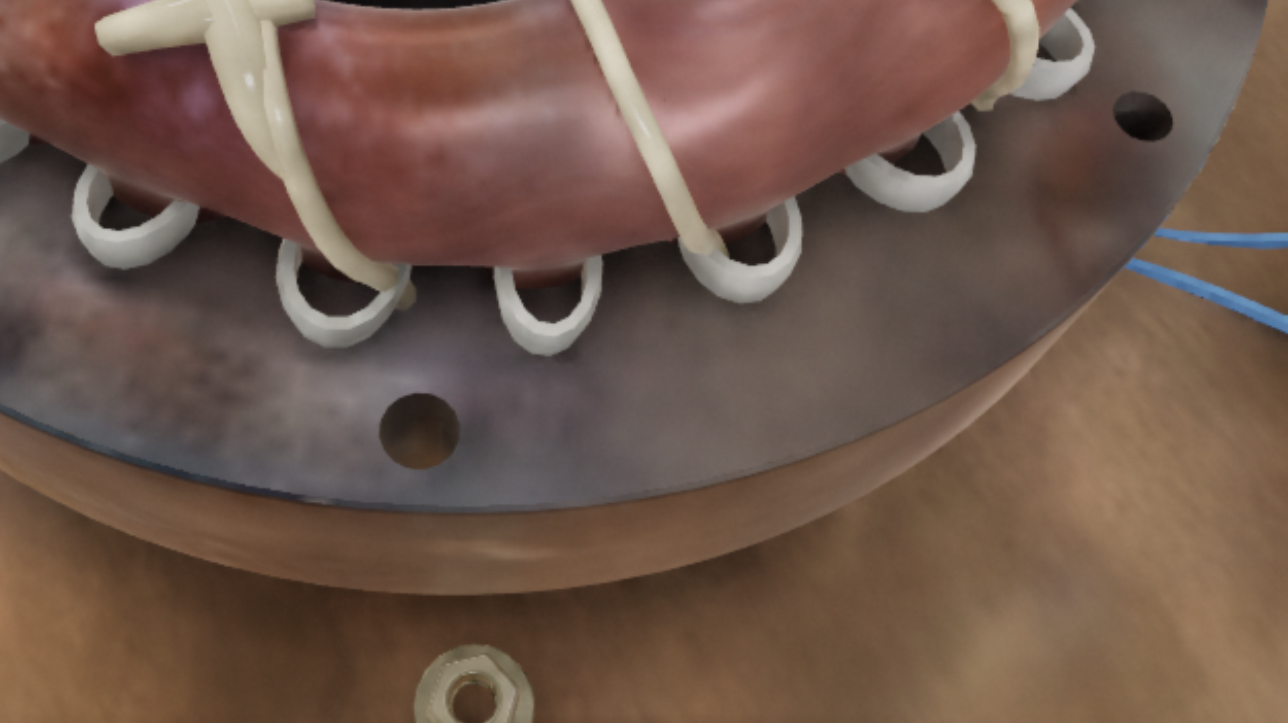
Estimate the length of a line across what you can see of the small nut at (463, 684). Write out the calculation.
Real span ≈ 1.0 cm
Edge pixels: (418, 684), (531, 684)
Span in pixels = 531 − 418 = 113 px
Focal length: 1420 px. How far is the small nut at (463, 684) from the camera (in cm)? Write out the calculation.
Distance = focal length × real span / span in pixels = 1420 × 1.0 / 113 = 12.6 cm
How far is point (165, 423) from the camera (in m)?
0.090
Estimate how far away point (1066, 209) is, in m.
0.100
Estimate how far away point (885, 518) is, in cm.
13.9
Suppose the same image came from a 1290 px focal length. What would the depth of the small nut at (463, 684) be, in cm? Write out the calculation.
Distance = focal length × real span / span in pixels = 1290 × 1.0 / 113 = 11.4 cm
